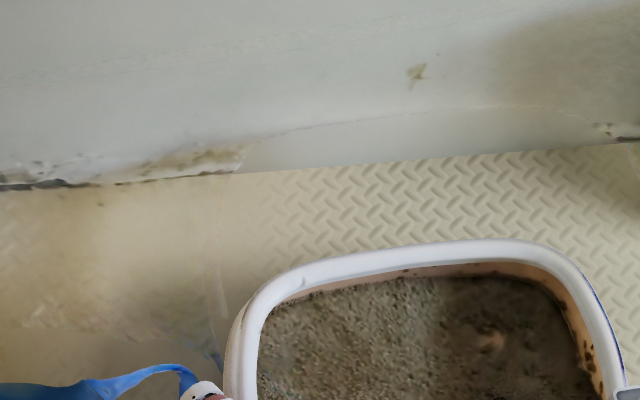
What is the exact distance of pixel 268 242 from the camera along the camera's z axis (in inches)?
100.64

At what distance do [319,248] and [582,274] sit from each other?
350 mm

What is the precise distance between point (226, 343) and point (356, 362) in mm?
166

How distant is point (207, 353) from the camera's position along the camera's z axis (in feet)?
8.122

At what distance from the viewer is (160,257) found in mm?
2544

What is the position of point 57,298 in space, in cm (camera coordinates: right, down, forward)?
(-32.3, 12.1, 251.3)

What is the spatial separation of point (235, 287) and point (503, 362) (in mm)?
343

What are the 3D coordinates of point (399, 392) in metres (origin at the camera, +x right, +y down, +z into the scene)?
(0.094, 0.228, 2.419)

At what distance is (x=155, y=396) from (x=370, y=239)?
1.115ft

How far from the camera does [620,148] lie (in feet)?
8.635

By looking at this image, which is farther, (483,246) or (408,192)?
(408,192)

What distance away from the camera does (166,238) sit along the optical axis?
8.393 ft

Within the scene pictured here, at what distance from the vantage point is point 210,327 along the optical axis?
2.494 metres

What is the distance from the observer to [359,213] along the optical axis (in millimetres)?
2579

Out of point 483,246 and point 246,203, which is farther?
point 246,203

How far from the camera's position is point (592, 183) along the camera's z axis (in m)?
2.604

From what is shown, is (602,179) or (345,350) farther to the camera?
(602,179)

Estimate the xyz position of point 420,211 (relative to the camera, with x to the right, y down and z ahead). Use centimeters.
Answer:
(12.7, 1.5, 258.1)

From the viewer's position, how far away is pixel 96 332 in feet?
8.167

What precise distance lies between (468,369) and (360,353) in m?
0.133

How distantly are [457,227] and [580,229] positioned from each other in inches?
6.10
